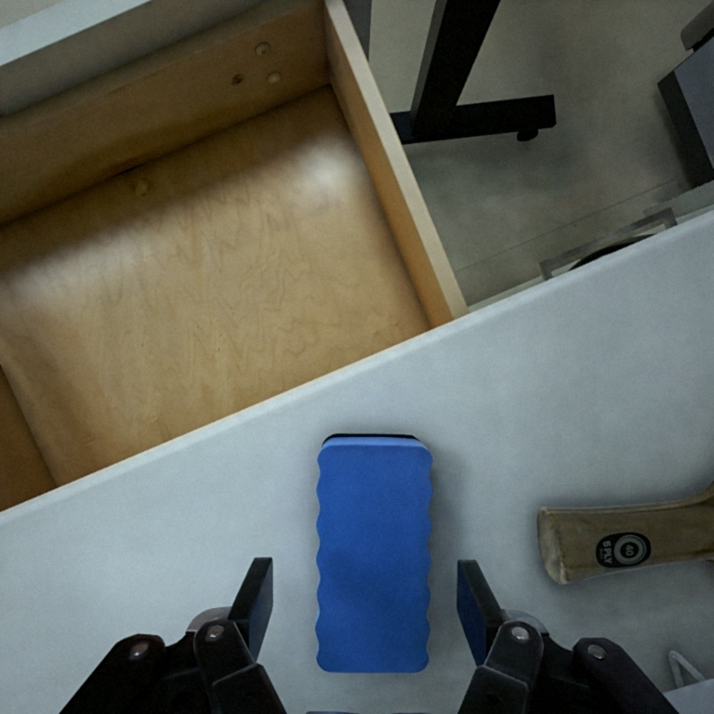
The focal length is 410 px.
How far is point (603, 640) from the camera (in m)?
0.114
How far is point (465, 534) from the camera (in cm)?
21.1
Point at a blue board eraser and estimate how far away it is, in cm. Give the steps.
Pixel: (358, 515)
Edge pixels: (373, 672), (375, 433)
Size in the image = √((375 - 373)² + (672 - 433)²) = 239 px
True size ≈ 10.9 cm
Depth = focal length · true size / size in the image = 410 · 10.9 / 239 = 18.7 cm
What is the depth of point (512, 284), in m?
1.060
